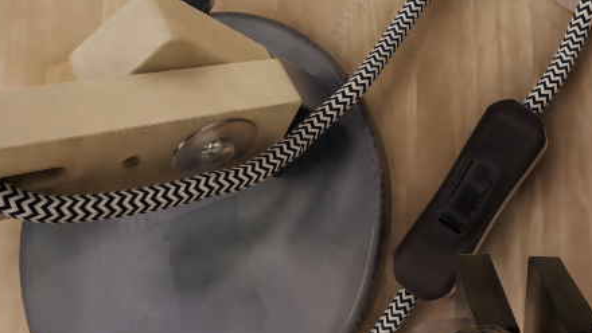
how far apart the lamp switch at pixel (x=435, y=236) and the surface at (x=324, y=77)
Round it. 3 inches
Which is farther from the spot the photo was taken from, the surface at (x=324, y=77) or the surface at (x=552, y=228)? the surface at (x=324, y=77)
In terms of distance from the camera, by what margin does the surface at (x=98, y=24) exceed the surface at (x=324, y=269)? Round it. 3 inches
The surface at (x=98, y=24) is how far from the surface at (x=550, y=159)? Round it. 8 inches
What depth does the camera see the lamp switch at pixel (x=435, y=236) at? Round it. 8 inches
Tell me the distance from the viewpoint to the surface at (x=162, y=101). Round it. 7 inches
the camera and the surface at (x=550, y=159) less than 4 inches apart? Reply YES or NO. NO
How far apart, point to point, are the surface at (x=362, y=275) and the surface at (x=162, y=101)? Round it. 3 inches
